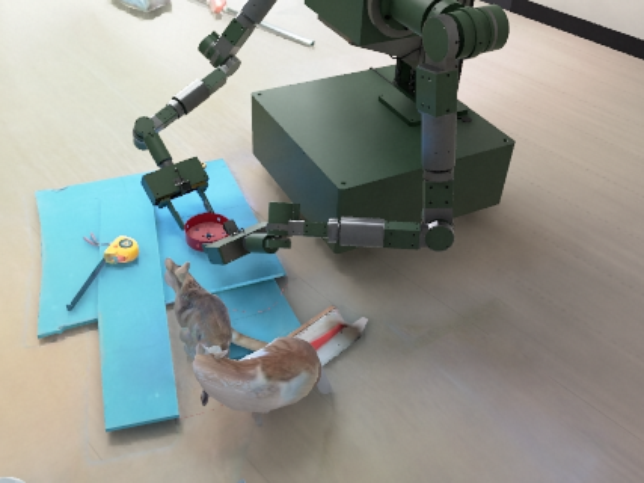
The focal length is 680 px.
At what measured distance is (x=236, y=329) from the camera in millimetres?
1486

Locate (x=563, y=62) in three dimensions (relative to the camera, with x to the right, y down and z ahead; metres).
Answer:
(0.957, -0.709, 2.689)

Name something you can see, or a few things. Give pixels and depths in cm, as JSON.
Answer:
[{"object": "metal tube", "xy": [293, 35], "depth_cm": 272.8}, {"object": "grey tabby kitten", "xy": [193, 301], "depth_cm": 140.3}, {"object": "long blue strip", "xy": [148, 382], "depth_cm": 133.9}, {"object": "large blue board", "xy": [62, 245], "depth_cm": 166.6}, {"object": "yellow tape measure", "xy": [125, 249], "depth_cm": 159.6}, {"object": "white board", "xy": [334, 326], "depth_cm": 149.9}]

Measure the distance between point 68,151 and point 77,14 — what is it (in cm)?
110.8

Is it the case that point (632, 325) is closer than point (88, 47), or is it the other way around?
point (632, 325)

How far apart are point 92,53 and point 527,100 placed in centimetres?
161.8

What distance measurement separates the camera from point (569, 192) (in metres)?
1.976

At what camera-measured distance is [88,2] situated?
2.969 metres

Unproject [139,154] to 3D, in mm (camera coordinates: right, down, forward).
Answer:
(-547, -260, 2035)

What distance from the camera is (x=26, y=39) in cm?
263.6

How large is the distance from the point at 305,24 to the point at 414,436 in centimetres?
205.1

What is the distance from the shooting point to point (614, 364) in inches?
57.75

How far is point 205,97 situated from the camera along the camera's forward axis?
1870 millimetres

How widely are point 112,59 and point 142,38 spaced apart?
0.710 ft

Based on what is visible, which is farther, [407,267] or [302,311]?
[407,267]

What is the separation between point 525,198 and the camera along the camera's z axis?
194.3 centimetres

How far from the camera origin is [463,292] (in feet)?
5.333

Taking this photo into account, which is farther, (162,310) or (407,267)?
(407,267)
